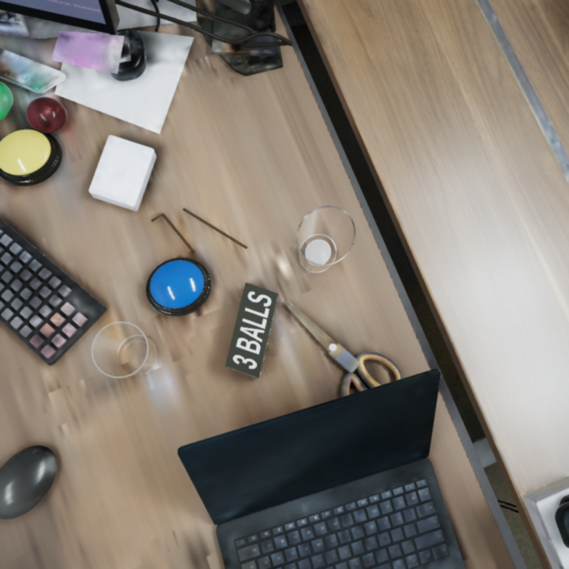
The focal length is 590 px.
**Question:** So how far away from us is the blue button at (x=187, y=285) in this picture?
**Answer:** 82.0 centimetres.

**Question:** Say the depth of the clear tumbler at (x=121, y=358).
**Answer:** 83.3 centimetres.

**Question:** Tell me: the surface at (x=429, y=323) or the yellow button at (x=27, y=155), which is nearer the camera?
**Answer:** The yellow button at (x=27, y=155).

